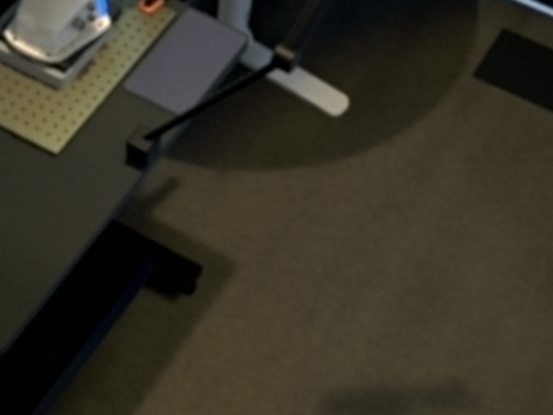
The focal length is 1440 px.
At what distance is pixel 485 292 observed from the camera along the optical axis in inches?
141.85

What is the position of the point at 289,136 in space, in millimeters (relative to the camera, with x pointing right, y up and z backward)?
(35, 191, -3846)

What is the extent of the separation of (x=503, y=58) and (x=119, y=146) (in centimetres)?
162.7

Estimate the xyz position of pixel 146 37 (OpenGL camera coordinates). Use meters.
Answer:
(-0.267, 0.350, -2.951)

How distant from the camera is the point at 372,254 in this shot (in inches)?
143.24

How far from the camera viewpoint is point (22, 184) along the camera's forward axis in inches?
106.78

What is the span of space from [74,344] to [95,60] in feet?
2.20

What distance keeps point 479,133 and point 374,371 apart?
0.82 metres

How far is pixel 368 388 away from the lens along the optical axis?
3406mm

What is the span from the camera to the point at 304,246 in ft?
11.92

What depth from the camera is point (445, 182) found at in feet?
12.47

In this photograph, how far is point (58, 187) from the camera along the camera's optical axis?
271.5 centimetres

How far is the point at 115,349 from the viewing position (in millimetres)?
3400

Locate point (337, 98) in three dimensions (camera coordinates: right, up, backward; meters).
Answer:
(0.165, 0.294, -3.919)

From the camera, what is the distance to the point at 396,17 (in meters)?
4.15
